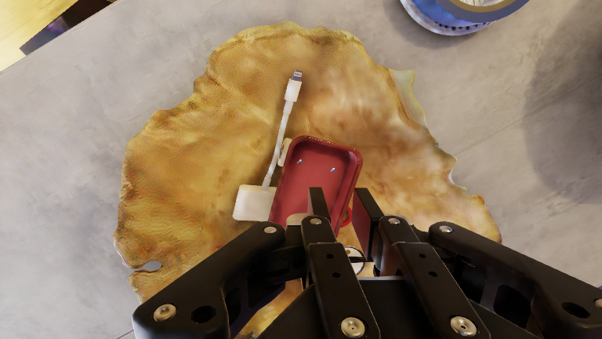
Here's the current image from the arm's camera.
Please tell me the depth of the surface at column 335, row 278 as seen from the camera. Report lengths in mm.
85
Can you see whether the surface at column 2, row 213 or the surface at column 452, row 15 is farther from the camera?
surface at column 2, row 213
Taking the surface at column 446, row 228 as the reference, how far behind it is the white adapter at pixel column 248, row 202 in depth, in mm?
110
I want to know how far the surface at column 463, row 52 is from the camera. Report lengths in mm.
243
distance the surface at column 507, row 85 and the surface at column 2, row 213
Report lengths in mm.
411
Work out how far the surface at column 446, row 228 is from the white adapter at pixel column 248, row 202. Report lengths in mm.
144
depth of the surface at column 507, row 85
Report lengths in mm.
256
